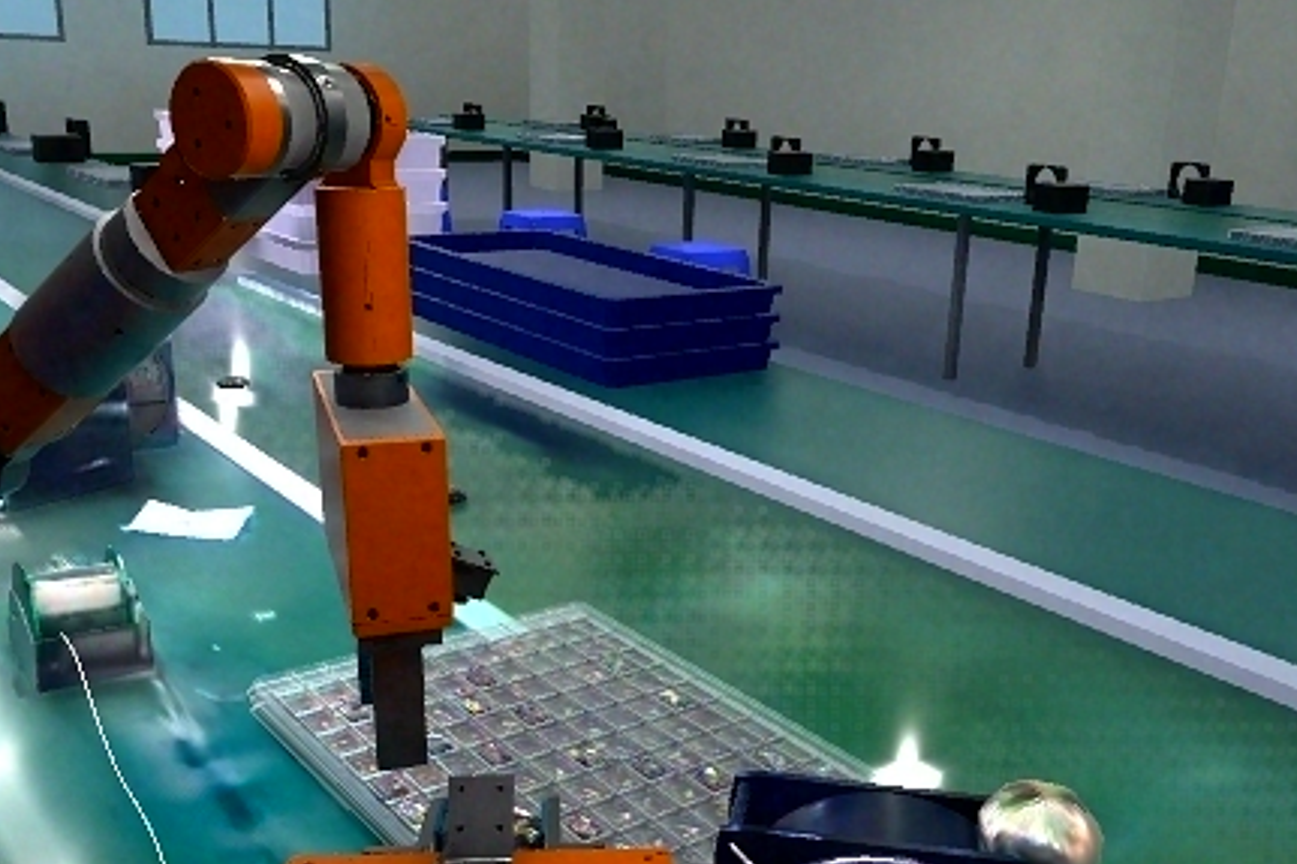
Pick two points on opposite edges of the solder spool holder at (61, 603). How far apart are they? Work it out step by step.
True size ≈ 10.0 cm
Edges: (9, 631), (143, 609)
Apparent size = sqrt((143 - 9)^2 + (631 - 609)^2) = 136 px
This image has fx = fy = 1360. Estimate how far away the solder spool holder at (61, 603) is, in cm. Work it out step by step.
Distance = focal length * true size / apparent size = 1360 * 10.0 / 136 = 100.0 cm
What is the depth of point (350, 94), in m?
0.572
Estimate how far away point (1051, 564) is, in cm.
137.7
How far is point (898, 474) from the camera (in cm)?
165.9
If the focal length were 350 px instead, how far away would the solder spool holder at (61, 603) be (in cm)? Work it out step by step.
Distance = focal length * true size / apparent size = 350 * 10.0 / 136 = 25.7 cm
